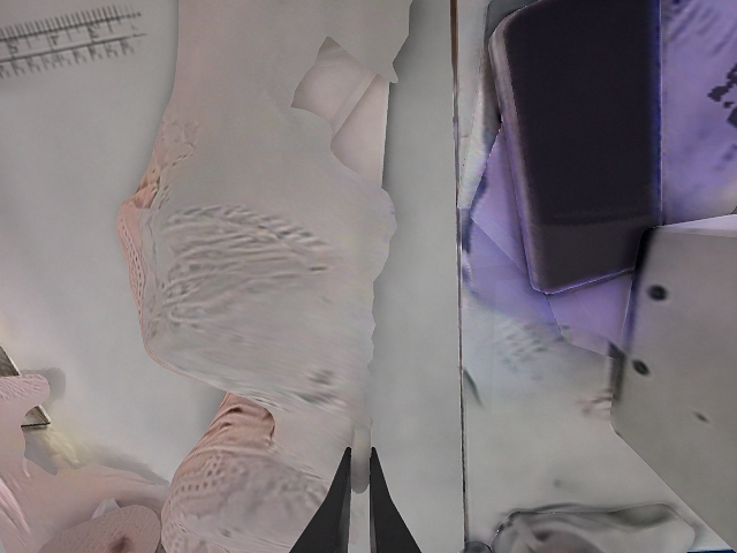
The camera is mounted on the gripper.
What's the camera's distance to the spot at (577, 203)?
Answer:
Somewhere near 135 millimeters.
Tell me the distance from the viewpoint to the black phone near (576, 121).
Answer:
The camera is 124 millimeters from the black phone near (576, 121).
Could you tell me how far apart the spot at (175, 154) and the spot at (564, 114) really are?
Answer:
approx 217 millimeters
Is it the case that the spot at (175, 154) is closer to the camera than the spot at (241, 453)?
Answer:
Yes.
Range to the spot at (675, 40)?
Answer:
Its depth is about 116 millimeters.
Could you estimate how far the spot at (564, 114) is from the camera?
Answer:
Roughly 123 millimeters from the viewpoint.
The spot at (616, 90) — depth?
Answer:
119 millimeters, roughly.
